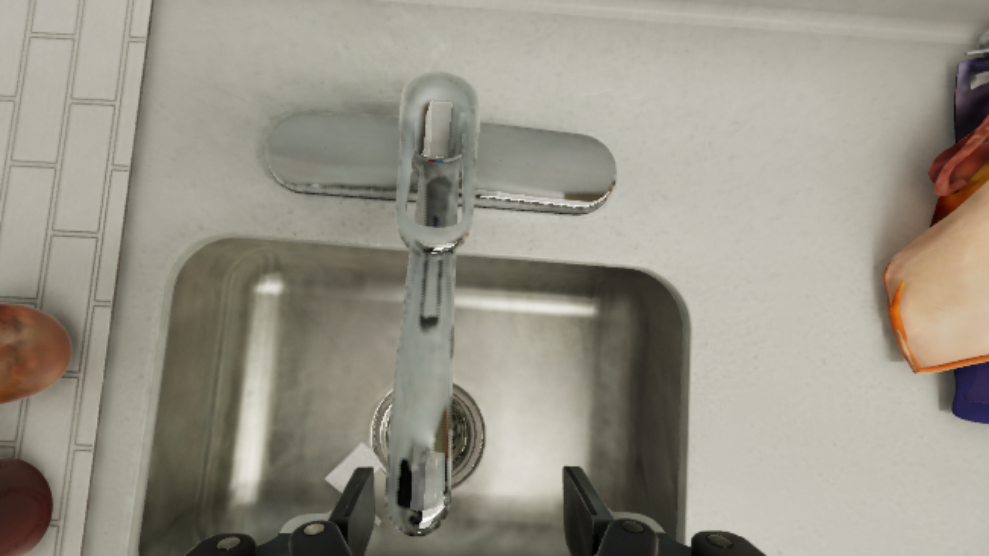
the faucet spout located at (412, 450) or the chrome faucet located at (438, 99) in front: The faucet spout.
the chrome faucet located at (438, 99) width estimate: 4 centimeters.
